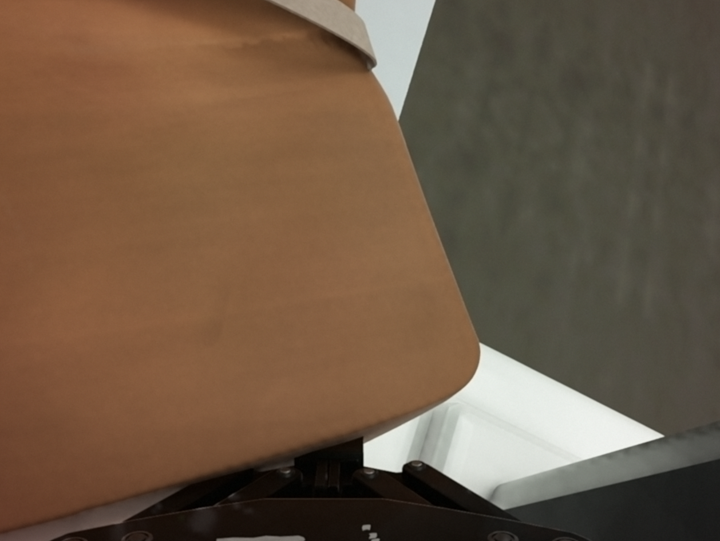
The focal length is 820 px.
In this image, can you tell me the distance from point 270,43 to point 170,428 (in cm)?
9.5

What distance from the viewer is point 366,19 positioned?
0.417 metres

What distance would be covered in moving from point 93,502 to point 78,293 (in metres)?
0.039

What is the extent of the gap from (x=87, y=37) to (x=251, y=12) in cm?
3.9

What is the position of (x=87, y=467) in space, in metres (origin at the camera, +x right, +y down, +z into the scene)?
(-0.050, 0.036, 0.151)

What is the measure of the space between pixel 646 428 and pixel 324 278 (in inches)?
34.24

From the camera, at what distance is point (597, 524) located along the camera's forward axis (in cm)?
60.9

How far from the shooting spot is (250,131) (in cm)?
18.5

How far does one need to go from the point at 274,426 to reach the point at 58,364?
0.142 feet

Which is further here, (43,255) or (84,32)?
(84,32)

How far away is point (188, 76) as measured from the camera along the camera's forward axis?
0.188 m

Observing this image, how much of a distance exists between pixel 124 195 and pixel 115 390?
40mm

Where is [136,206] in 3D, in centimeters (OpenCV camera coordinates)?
(-4.6, -1.3, 16.9)

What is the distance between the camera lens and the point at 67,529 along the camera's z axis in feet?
0.536

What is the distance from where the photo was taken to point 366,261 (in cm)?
18.5

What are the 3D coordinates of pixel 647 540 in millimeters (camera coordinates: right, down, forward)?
(191, 179, 548)

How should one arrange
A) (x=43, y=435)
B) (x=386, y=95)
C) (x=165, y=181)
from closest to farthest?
(x=43, y=435) < (x=165, y=181) < (x=386, y=95)

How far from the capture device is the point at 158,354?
0.530ft

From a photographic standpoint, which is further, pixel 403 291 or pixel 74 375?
pixel 403 291

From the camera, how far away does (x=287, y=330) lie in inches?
6.81

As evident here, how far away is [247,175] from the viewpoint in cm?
18.1

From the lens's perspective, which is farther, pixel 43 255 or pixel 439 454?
pixel 439 454

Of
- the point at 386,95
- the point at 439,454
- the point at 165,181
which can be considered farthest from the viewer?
the point at 439,454
